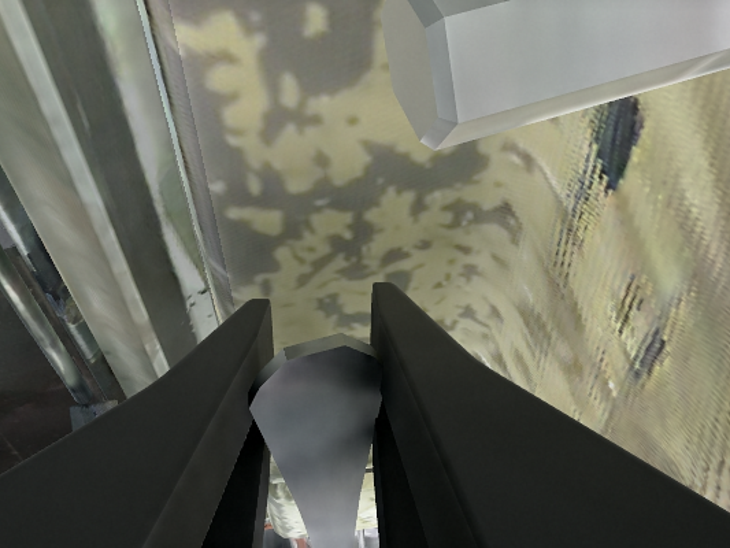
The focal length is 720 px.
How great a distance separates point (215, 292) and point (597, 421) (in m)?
0.092

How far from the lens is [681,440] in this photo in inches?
5.79

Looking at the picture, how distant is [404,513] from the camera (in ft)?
0.274

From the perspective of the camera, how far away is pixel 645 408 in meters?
0.152

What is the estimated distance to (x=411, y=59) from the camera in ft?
0.170

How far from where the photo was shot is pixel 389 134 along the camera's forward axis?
12.3 cm

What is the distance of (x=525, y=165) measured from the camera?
13.4 cm

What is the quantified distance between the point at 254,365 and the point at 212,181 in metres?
0.053

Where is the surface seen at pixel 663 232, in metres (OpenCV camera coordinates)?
(0.049, -0.007, 0.122)

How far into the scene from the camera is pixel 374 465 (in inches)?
3.66

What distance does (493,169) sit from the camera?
0.136 m

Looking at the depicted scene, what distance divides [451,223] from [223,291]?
5.0 centimetres

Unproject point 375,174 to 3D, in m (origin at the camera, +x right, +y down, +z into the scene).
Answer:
(0.002, -0.018, 0.131)

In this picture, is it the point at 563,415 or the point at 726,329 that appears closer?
the point at 563,415

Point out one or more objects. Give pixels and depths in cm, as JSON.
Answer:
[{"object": "metal spoon", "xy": [314, 437], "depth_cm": 9.0}]

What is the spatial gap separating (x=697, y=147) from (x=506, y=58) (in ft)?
0.234

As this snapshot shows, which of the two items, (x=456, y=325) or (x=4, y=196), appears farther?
(x=4, y=196)

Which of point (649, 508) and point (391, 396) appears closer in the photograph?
point (649, 508)
